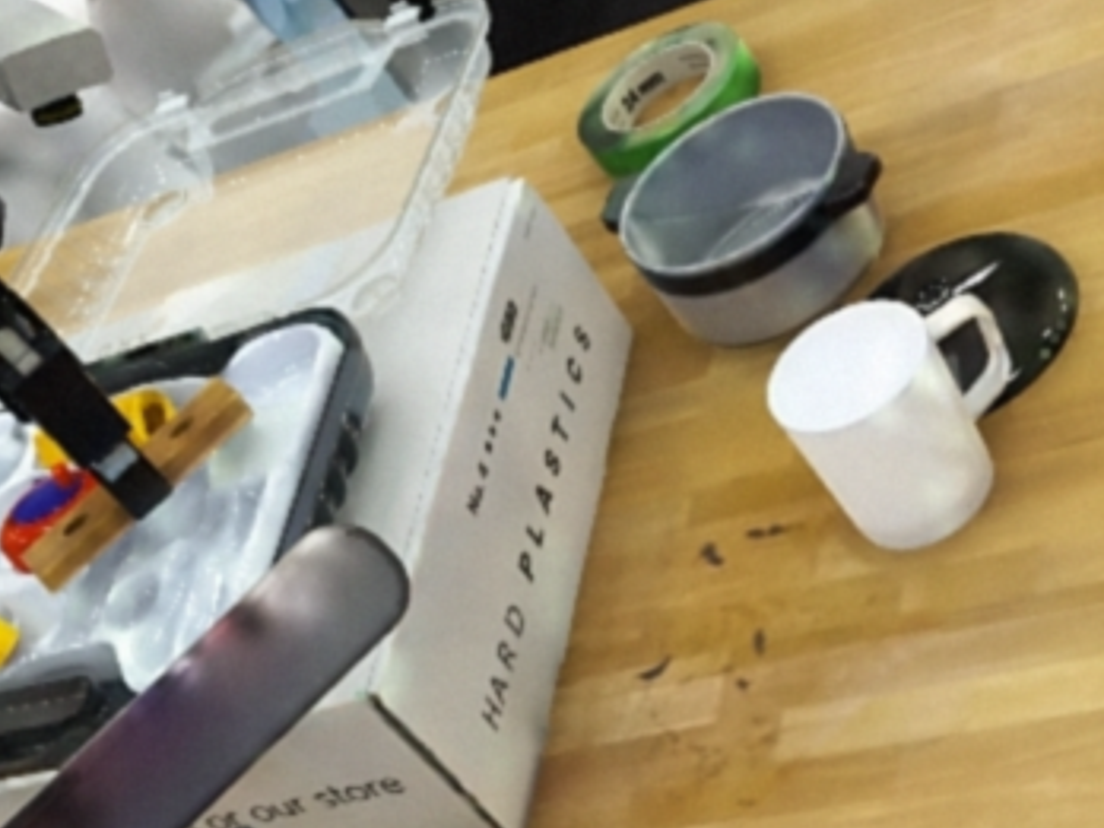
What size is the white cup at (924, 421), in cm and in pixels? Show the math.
True size ≈ 10.1 cm
Edge pixels: (840, 310), (983, 498)
Size in pixels = √((983 - 840)² + (498 - 310)²) = 236 px
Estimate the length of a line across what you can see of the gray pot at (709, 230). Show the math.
True size ≈ 11.9 cm
Edge pixels: (657, 292), (858, 152)
Size in pixels = √((858 - 657)² + (292 - 152)²) = 245 px
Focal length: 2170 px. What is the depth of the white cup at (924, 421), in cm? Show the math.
Depth = focal length · true size / size in pixels = 2170 · 10.1 / 236 = 92.9 cm
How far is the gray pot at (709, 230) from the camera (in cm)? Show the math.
Depth = focal length · true size / size in pixels = 2170 · 11.9 / 245 = 105.4 cm
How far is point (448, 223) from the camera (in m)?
1.072
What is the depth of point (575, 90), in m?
1.330
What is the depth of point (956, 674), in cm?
88.6
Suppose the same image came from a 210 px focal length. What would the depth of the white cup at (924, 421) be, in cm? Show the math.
Depth = focal length · true size / size in pixels = 210 · 10.1 / 236 = 9.0 cm
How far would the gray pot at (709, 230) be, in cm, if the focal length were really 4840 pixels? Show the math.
Depth = focal length · true size / size in pixels = 4840 · 11.9 / 245 = 235.1 cm
